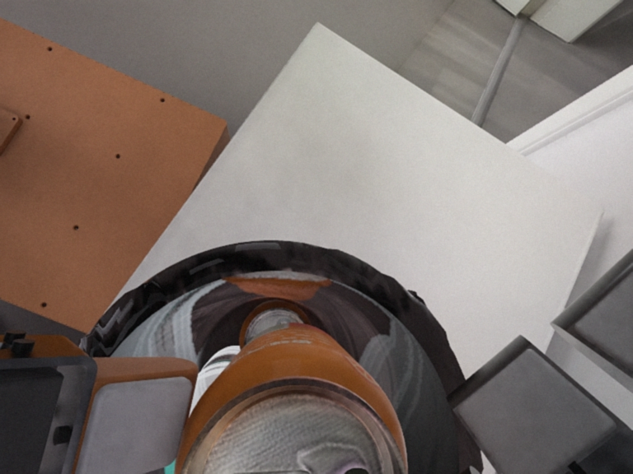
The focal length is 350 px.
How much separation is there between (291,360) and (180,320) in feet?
0.46

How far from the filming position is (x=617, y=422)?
7.4 centimetres

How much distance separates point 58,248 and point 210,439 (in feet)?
2.84

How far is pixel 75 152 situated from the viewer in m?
0.80

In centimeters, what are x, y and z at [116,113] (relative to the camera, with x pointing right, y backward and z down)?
(-48.0, -82.9, -29.6)

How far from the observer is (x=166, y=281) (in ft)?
0.53

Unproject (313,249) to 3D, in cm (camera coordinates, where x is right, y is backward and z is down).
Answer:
(-0.1, -17.1, 0.6)

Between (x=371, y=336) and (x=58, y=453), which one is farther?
(x=371, y=336)

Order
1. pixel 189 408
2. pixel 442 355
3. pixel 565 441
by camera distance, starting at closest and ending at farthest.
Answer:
pixel 565 441 < pixel 189 408 < pixel 442 355

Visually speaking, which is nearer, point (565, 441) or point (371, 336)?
point (565, 441)

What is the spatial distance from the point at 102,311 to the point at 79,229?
0.632 feet

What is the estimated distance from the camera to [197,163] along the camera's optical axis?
837 mm

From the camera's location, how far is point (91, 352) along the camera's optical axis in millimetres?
149

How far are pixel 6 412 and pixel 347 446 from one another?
7.4 centimetres

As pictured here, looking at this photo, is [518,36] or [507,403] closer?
[507,403]

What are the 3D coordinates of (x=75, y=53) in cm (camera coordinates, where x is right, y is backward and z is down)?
(-58.6, -83.9, -44.7)

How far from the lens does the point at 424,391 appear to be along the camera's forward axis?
189 millimetres

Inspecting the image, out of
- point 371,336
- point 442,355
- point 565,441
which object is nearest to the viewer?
point 565,441

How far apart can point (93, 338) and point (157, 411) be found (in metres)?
0.08

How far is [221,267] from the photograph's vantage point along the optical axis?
0.16 metres

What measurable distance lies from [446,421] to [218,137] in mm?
823

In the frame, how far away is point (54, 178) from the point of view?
785 mm

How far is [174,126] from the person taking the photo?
84.4 centimetres
